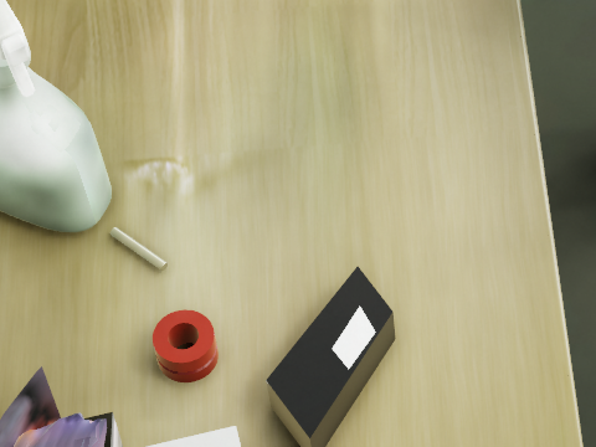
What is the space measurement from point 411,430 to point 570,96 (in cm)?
113.7

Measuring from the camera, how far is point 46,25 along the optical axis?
201.2 centimetres

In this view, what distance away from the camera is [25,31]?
6.593ft

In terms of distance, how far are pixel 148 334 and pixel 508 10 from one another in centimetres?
42.9

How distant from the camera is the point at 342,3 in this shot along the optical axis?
199.9 cm

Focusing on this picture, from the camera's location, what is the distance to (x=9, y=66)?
171.5 centimetres

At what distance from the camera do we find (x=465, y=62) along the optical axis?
195.1 cm

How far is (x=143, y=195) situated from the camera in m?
1.901

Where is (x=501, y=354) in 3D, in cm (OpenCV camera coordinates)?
(15.6, 10.1, 178.7)

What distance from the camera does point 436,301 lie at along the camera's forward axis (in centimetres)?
181.9

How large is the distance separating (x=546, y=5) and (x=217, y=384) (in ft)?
4.061

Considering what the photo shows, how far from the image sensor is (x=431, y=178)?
1.886 meters

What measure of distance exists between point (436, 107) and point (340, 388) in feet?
0.993

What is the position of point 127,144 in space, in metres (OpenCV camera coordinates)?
(-0.142, -0.066, 1.931)

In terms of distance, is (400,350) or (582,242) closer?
(400,350)

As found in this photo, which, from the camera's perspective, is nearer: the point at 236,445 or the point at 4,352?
the point at 236,445

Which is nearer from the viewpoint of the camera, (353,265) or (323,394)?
(323,394)
